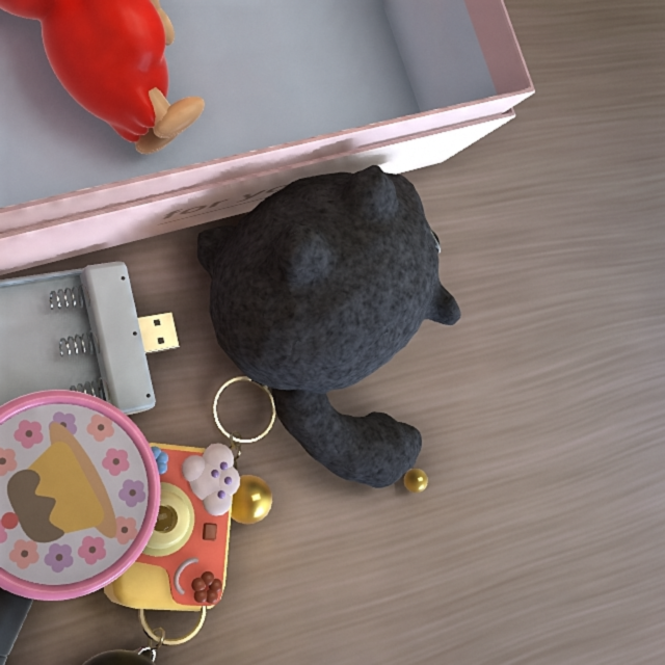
Tell me how far into the scene the pink box near <54, 239> sits, measured from the camera. I need it in inches.
Answer: 12.0
camera to the black plush cat near <319, 311> distance pls
I need it in inches.
Answer: 12.2
Measured from the camera, is the point at <434, 544> farther than the red figure keychain near <123, 48>? Return a boolean.
Answer: True
Guess how far the point at <622, 152> is from the lens. I need it in inches.
Answer: 17.7
Next, the distance between the point at <551, 528> and the black plush cat near <319, 311>. I need it in inches.
Answer: 5.9
What is the distance between the point at <622, 152> and the pink box near <54, 239>, measured point to point? I need it in inches.
Answer: 10.1
What is the depth value of the point at <341, 127>? I need it in inches.
Answer: 15.3
